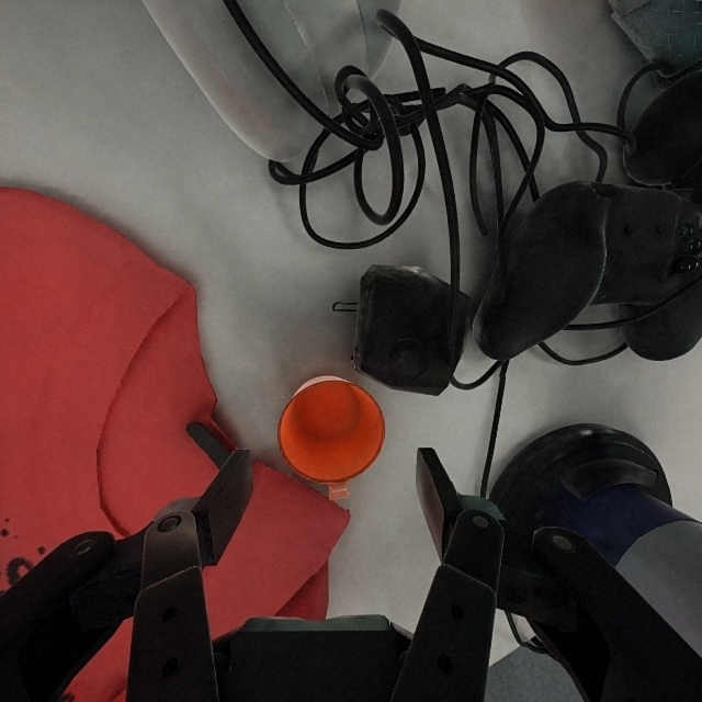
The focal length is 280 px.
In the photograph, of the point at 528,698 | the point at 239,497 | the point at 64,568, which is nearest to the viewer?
the point at 64,568

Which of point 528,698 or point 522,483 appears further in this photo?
point 528,698

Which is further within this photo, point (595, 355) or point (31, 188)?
point (595, 355)

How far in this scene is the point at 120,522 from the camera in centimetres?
17.2

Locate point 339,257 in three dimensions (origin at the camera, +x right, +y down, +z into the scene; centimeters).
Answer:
(-0.7, -6.1, 18.0)

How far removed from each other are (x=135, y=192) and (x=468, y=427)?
261mm

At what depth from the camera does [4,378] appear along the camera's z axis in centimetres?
15.2

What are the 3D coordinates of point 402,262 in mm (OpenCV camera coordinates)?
(34, -59, 186)

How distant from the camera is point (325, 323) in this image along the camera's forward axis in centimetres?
18.3

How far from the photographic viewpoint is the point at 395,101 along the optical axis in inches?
5.79

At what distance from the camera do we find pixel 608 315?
0.707ft

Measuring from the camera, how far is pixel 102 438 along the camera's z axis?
164 mm

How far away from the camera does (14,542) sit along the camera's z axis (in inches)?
6.45

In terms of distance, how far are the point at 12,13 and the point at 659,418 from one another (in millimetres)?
497

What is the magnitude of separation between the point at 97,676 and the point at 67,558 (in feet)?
0.668

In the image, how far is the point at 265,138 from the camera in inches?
5.14

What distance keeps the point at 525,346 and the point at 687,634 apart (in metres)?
0.148

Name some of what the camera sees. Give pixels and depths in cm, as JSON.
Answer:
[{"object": "orange toy cup", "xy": [326, 427], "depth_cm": 18.9}, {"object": "small black box", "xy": [400, 355], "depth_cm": 14.2}]
